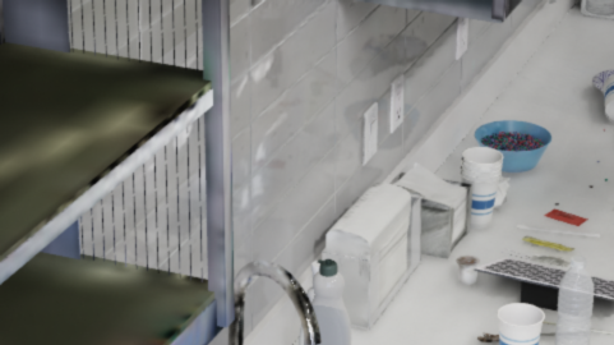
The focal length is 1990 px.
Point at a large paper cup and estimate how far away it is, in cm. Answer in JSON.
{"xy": [513, 340], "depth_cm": 363.8}
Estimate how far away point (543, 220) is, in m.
4.270
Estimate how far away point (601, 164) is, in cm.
453.9
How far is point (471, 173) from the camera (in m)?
4.161
